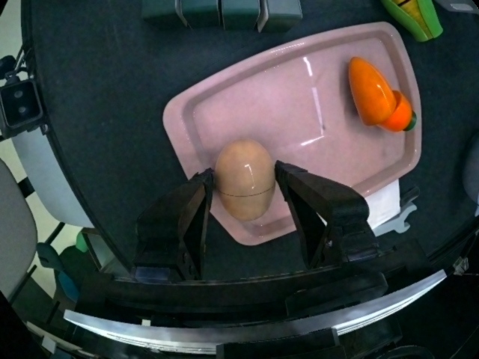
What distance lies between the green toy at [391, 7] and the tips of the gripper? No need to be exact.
approx. 0.19 meters
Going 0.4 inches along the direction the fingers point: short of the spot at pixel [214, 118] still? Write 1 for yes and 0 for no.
1
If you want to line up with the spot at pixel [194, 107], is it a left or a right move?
left
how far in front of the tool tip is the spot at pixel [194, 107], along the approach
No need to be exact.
approx. 0.02 meters
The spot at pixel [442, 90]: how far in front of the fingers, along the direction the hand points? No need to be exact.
approx. 0.03 meters
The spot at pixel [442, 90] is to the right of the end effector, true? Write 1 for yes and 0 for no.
1
